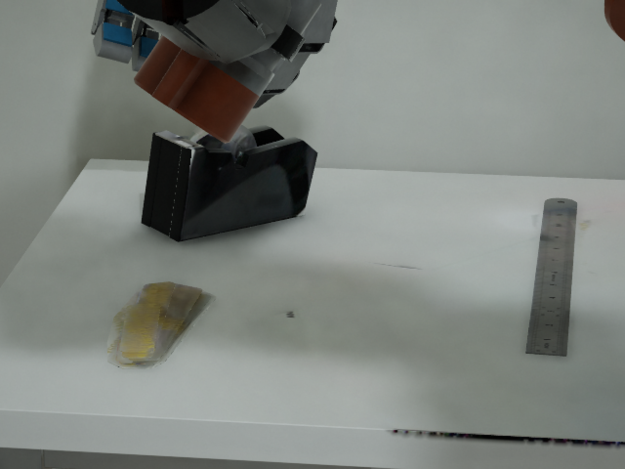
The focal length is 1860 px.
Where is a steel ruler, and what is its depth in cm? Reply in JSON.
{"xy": [558, 308], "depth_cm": 124.7}
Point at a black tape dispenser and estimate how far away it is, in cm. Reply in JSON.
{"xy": [191, 178], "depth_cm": 136.0}
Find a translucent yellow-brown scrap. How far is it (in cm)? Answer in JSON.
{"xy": [145, 317], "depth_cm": 120.5}
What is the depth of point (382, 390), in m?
1.12
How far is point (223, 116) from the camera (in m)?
1.09
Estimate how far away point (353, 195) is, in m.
1.48
